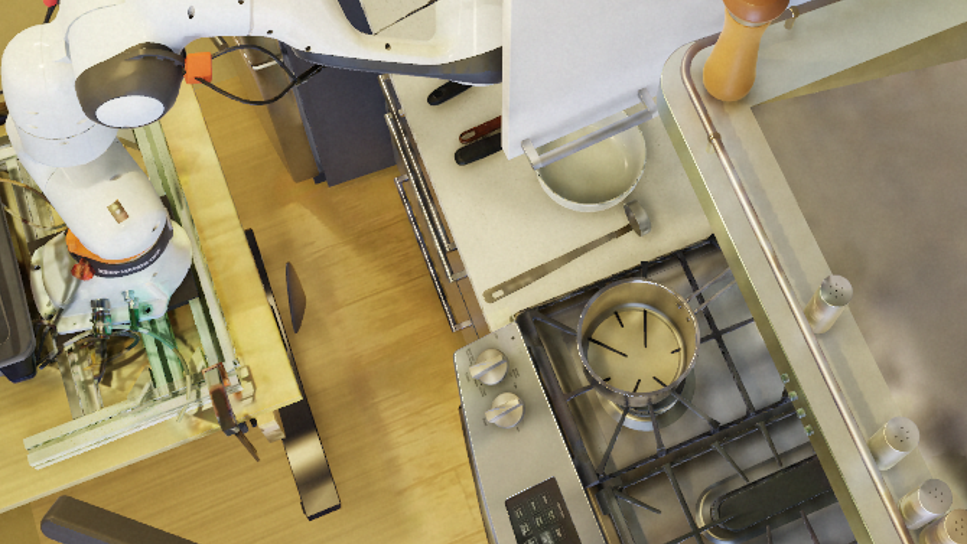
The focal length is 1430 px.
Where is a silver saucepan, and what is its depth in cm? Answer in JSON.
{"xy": [666, 318], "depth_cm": 214.3}
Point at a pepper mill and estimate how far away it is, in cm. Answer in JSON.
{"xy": [735, 51], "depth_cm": 137.7}
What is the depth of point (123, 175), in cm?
177.1
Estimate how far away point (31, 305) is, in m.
2.109
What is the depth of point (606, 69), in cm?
164.7
